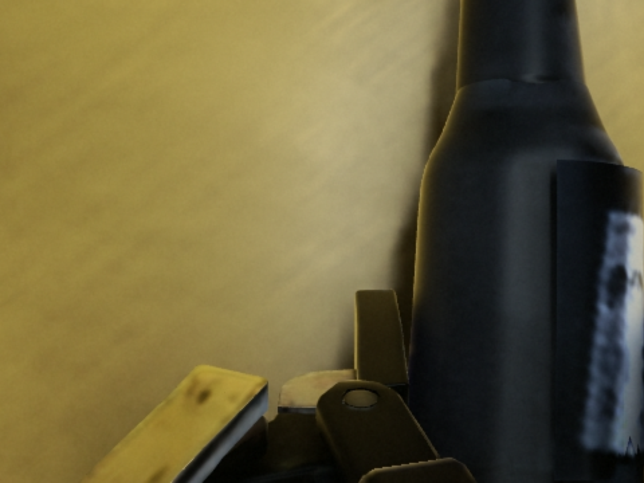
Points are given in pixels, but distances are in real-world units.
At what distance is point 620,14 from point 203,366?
12.7 cm

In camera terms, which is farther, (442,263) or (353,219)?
(353,219)

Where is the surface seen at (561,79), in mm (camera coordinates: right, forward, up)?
(39, 154, 26)

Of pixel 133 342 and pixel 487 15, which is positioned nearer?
pixel 487 15

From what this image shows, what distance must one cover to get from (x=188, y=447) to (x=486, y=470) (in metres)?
0.053

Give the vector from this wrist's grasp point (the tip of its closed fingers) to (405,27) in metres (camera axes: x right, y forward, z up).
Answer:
(-0.015, 0.027, 0.063)

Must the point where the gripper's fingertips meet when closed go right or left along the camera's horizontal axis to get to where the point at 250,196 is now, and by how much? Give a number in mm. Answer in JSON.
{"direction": "left", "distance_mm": 48}

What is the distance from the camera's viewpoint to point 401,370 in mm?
138

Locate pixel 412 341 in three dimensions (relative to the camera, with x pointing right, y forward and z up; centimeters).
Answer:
(1.5, 15.7, -1.7)

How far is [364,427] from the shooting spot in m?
0.118

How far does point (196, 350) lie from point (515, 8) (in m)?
0.092

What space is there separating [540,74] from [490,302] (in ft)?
0.127

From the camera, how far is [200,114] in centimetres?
19.8

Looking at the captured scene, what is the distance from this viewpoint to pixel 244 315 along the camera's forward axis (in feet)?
0.634

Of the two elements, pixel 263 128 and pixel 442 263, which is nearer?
pixel 442 263

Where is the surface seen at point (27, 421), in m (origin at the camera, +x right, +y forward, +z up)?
(-0.061, 0.191, -0.037)

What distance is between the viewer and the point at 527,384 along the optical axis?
0.142 metres

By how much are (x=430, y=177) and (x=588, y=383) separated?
0.041 metres

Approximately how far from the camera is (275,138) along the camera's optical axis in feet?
0.648

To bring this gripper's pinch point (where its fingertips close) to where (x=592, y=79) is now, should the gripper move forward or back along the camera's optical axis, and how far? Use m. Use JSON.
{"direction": "forward", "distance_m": 0.026}

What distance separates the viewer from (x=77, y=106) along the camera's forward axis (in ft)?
0.652

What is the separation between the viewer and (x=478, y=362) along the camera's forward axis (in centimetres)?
14.4

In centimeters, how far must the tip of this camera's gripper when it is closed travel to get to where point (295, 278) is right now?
4.5

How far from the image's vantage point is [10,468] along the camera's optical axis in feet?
0.625

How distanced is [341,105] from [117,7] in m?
0.053
